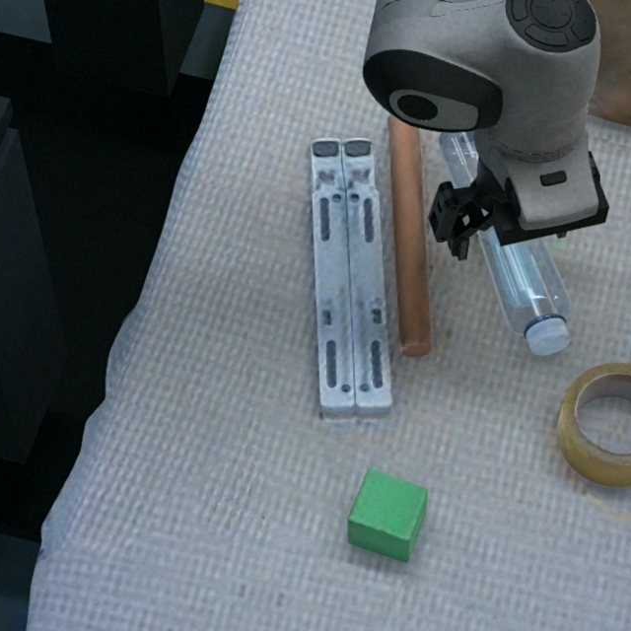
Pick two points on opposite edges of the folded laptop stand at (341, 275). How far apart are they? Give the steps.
True span ~ 6.2 cm
Endpoints: (314, 277), (384, 274)
Span in pixels = sqrt((384 - 314)**2 + (277 - 274)**2) = 70 px
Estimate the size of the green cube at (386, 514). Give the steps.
True span ~ 6.9 cm
Endpoints: (373, 552), (400, 478)
Span in pixels = sqrt((400 - 373)**2 + (552 - 478)**2) = 79 px
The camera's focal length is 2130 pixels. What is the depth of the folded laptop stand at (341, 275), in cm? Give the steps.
Distance = focal length * true span / span in pixels = 2130 * 6.2 / 70 = 188.7 cm
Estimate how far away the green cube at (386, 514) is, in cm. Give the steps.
Distance = focal length * true span / span in pixels = 2130 * 6.9 / 79 = 186.0 cm
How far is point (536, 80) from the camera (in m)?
1.597
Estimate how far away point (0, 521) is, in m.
2.398
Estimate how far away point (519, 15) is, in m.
1.579
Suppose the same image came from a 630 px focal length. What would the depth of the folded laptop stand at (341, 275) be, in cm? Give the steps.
Distance = focal length * true span / span in pixels = 630 * 6.2 / 70 = 55.8 cm
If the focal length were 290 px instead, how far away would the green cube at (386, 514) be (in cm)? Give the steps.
Distance = focal length * true span / span in pixels = 290 * 6.9 / 79 = 25.3 cm
